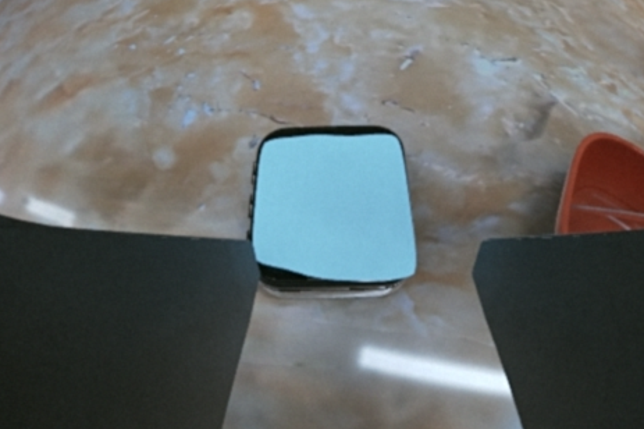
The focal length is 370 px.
the metal tweezers at x=618, y=213 offset from gripper (L/R)	Right 4.8 inches.
the point at x=192, y=226 offset from gripper (L/R)	Left 3.1 inches.
the metal tweezers at x=618, y=213 depth (from camera)	5.6 inches.
left/right shift for the point at x=391, y=215	Right 0.5 inches.
